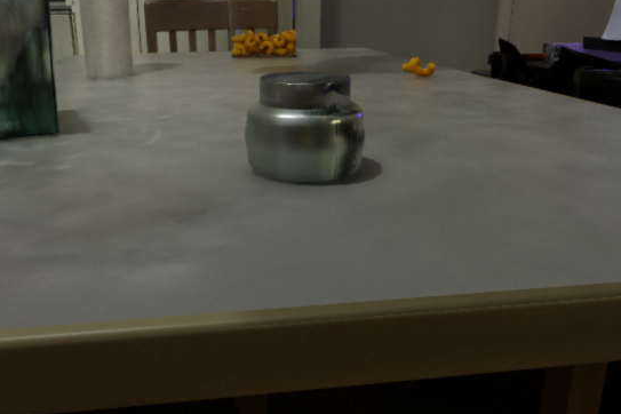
the depth at the silver round jar lid located at (283, 88)? (Unit: mm)
=> The silver round jar lid located at (283, 88) is at a depth of 327mm.
100mm wide hole, the silver round jar located at (273, 142) pass or not
(yes/no)
=> yes
how long is the thing, the silver round jar located at (273, 142)
(Unit: mm)
=> Tip to tip, the silver round jar located at (273, 142) measures about 78mm.
